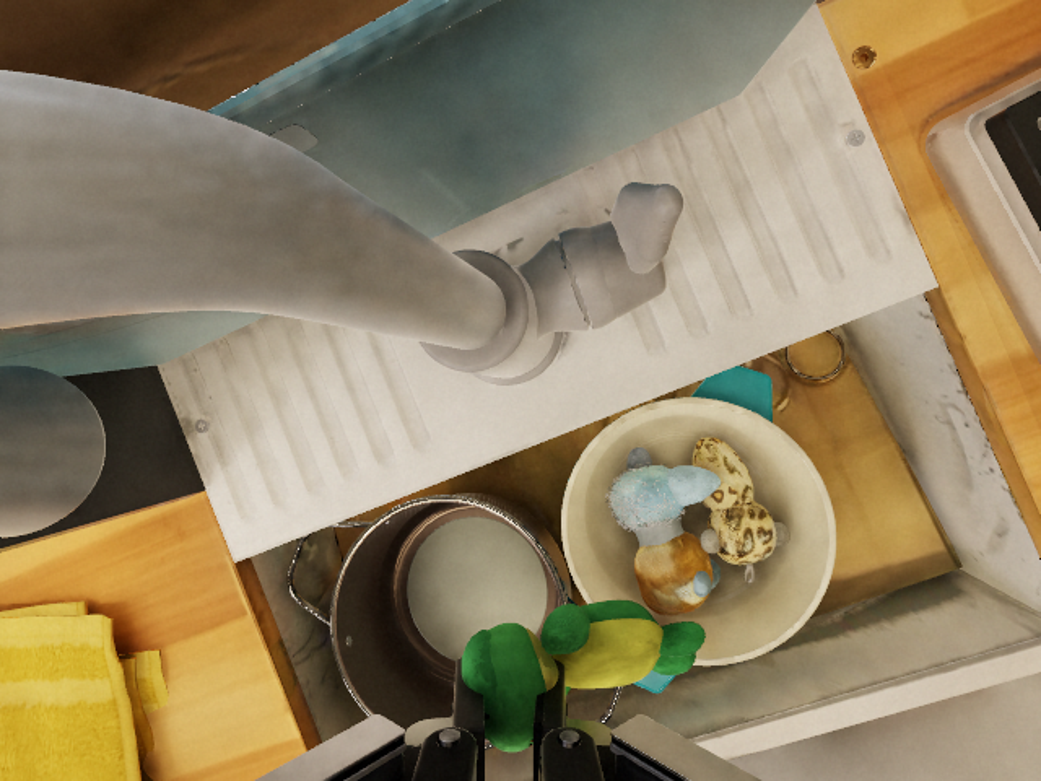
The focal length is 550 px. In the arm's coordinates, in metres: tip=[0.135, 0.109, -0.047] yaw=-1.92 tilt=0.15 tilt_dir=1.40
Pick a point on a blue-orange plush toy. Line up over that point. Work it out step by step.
Blue-orange plush toy: at (661, 552)
Going straight down, the gripper lands at: (518, 666)
Offset right in the picture ≈ 0.056 m
Offset up in the picture ≈ 0.002 m
Picture right, in the arm's axes = (cos(yaw), sin(yaw)) = (cos(-1.92), sin(-1.92)) = (-0.342, -0.940)
Picture up, in the arm's axes = (-sin(yaw), cos(yaw)) = (0.940, -0.342)
Move = offset right · picture right + offset up · picture up = 0.056 · (-0.342, -0.940) + 0.002 · (0.940, -0.342) = (-0.017, -0.053) m
Target = tip + move = (0.135, 0.109) + (-0.017, -0.053) = (0.118, 0.056) m
Length of the move = √((-0.017)² + (-0.053)²) = 0.056 m
Lined up before moving (within 0.02 m)? 0.056 ≥ 0.02, so no
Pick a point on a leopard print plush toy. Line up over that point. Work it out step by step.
Leopard print plush toy: at (729, 537)
Going straight down, the gripper lands at: (518, 666)
Offset right in the picture ≈ 0.090 m
Offset up in the picture ≈ 0.010 m
Picture right, in the arm's axes = (cos(yaw), sin(yaw)) = (cos(-1.92), sin(-1.92)) = (-0.342, -0.940)
Picture up, in the arm's axes = (-sin(yaw), cos(yaw)) = (0.940, -0.342)
Move = offset right · picture right + offset up · picture up = 0.090 · (-0.342, -0.940) + 0.010 · (0.940, -0.342) = (-0.021, -0.088) m
Target = tip + move = (0.135, 0.109) + (-0.021, -0.088) = (0.114, 0.021) m
Length of the move = √((-0.021)² + (-0.088)²) = 0.090 m
Lined up before moving (within 0.02 m)? 0.090 ≥ 0.02, so no
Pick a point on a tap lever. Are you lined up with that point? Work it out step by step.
Tap lever: at (627, 272)
Going straight down, the gripper lands at: (518, 666)
Offset right in the picture ≈ 0.034 m
Offset up in the picture ≈ 0.124 m
Picture right, in the arm's axes = (cos(yaw), sin(yaw)) = (cos(-1.92), sin(-1.92)) = (-0.342, -0.940)
Picture up, in the arm's axes = (-sin(yaw), cos(yaw)) = (0.940, -0.342)
Move = offset right · picture right + offset up · picture up = 0.034 · (-0.342, -0.940) + 0.124 · (0.940, -0.342) = (0.105, -0.074) m
Target = tip + move = (0.135, 0.109) + (0.105, -0.074) = (0.240, 0.035) m
Length of the move = √(0.105² + (-0.074)²) = 0.128 m
Lined up (within 0.02 m)? 0.128 ≥ 0.02, so no
